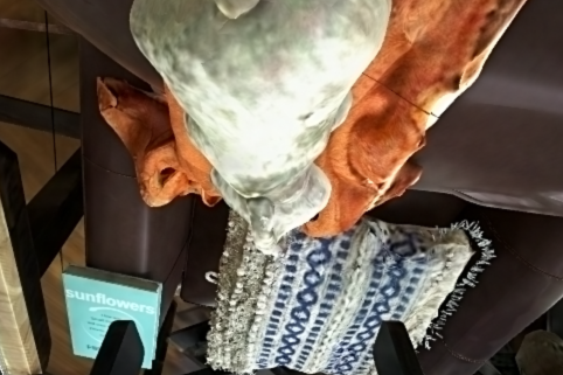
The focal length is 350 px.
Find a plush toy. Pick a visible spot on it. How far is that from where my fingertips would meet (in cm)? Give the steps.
Where the fingertips would meet: pixel (258, 306), depth ~ 13.7 cm
Plush toy: pixel (251, 9), depth ~ 11.5 cm
Forward = object depth - fingertip depth = 11.5 - 13.7 = -2.2 cm
Right of the fingertips ~ -0.2 cm
Down from the fingertips ~ -10.3 cm
Distance = sqrt(forward**2 + right**2 + down**2) = sqrt((-2.2)**2 + (-0.2)**2 + (-10.3)**2) = 10.5 cm
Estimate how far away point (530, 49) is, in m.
0.223
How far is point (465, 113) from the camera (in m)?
0.257
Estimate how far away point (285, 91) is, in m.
0.134
